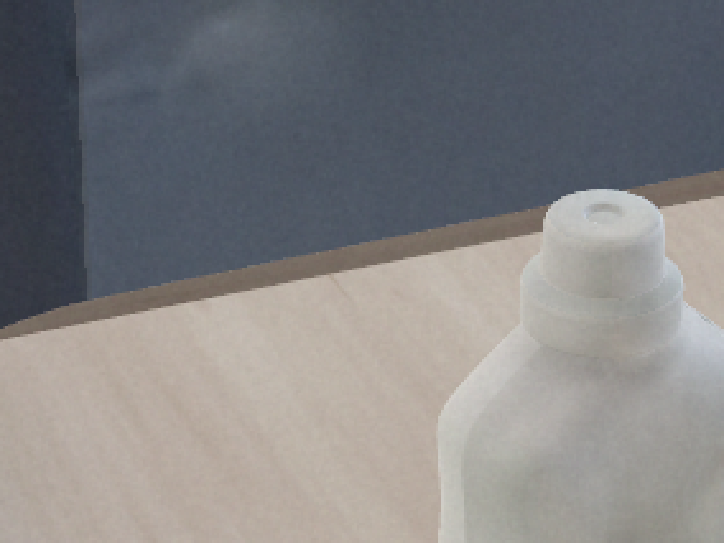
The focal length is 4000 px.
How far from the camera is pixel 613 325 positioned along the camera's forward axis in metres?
0.469

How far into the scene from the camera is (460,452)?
47.2 cm

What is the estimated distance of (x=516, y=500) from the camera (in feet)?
1.545

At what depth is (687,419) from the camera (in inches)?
18.94

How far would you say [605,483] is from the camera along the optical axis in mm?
474

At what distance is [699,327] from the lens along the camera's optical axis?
48.6cm

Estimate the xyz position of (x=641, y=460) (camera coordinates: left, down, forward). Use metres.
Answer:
(-0.033, 0.023, 0.477)

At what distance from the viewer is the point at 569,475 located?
0.470 m

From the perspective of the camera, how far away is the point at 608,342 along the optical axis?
0.471 meters

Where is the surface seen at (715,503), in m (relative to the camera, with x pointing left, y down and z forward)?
(-0.043, 0.029, 0.492)

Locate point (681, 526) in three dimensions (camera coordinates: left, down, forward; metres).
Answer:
(-0.039, 0.031, 0.489)

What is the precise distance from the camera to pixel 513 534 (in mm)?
474
